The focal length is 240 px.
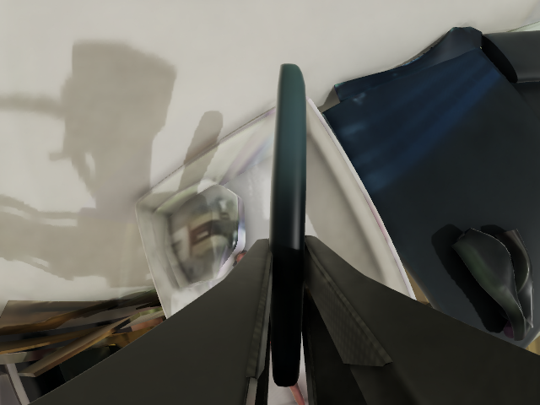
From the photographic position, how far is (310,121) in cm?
16.9

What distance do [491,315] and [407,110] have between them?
0.555 ft

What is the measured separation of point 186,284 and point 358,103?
0.650ft

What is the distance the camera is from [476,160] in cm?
12.8

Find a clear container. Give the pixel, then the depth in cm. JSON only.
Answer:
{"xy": [203, 246], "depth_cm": 17.4}

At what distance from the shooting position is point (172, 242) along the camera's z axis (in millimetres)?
191

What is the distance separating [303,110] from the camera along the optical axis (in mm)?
61

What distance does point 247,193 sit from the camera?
7.70 inches

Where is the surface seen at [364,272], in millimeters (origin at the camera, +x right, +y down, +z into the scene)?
(70, 52, 159)

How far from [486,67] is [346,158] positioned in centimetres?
19.2

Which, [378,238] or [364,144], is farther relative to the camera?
[364,144]

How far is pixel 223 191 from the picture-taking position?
7.49 inches

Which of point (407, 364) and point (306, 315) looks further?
point (306, 315)

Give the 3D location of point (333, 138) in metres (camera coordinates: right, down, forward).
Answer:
(0.039, -0.039, 0.136)

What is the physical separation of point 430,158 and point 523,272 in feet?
0.358

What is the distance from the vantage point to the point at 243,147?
17.2 cm

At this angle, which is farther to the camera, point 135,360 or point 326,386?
point 326,386

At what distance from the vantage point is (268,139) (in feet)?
0.582
